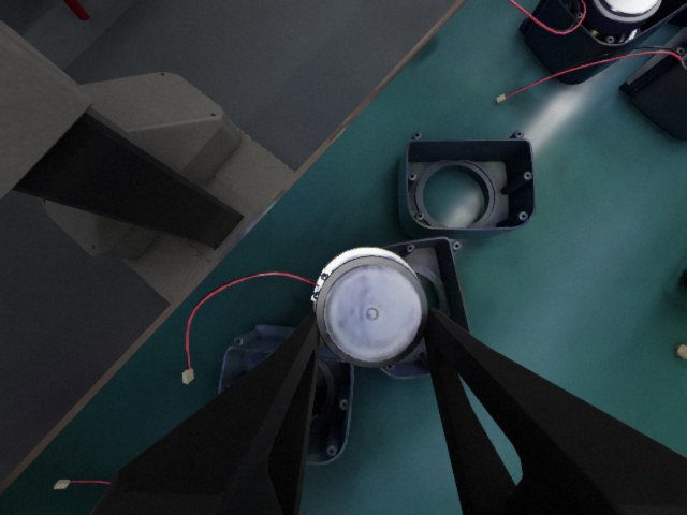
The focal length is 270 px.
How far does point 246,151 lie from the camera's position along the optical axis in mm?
767

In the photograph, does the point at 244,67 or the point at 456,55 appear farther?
the point at 244,67

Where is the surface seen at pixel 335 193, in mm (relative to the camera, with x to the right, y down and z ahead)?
(-6, -50, 206)

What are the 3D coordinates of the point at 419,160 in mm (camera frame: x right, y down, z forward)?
(55, -71, 193)

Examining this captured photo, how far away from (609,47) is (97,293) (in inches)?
54.42

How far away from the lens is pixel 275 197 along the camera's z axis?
20.8cm

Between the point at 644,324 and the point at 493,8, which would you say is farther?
the point at 493,8

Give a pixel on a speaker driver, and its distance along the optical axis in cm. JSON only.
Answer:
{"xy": [365, 300], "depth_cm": 10.3}

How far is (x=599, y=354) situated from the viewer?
183 mm

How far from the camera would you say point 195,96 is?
66.9cm

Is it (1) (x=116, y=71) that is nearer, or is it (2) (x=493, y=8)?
(2) (x=493, y=8)

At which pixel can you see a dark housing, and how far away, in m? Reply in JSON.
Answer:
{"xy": [515, 200], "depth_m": 0.180}

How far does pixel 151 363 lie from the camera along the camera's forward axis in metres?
0.20

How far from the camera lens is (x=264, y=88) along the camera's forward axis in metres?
1.05

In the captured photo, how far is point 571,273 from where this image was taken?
0.625 feet

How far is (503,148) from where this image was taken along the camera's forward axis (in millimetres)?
176

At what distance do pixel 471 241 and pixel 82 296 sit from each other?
4.379ft

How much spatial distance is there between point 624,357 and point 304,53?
1.30 meters

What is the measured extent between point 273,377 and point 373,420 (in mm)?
151
